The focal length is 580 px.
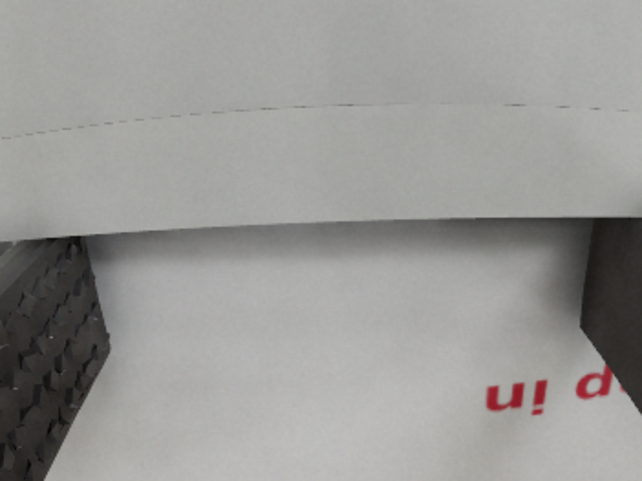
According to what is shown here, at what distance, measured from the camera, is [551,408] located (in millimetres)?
104

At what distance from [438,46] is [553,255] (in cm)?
4.3

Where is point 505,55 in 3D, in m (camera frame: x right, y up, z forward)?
(0.023, 0.024, 0.069)

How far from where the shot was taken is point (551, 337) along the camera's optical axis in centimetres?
9.8

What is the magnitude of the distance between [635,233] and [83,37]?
0.08 metres

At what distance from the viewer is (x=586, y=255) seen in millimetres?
92

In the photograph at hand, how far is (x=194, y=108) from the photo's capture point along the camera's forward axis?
0.07m

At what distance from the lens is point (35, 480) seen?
6.2 cm

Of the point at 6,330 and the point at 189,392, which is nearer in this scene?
the point at 6,330

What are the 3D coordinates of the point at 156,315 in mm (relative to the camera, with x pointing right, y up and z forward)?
(-28, -13, 97)

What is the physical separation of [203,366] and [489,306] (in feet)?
0.17

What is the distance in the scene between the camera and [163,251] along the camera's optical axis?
9.2 centimetres

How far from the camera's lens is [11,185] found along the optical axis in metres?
0.07

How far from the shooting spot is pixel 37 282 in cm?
7.1

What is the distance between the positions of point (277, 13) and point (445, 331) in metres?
0.06

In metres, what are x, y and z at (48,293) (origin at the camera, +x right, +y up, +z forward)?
(-0.038, -0.007, 0.075)

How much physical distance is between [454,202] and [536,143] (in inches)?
0.53

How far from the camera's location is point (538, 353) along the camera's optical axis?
100 mm
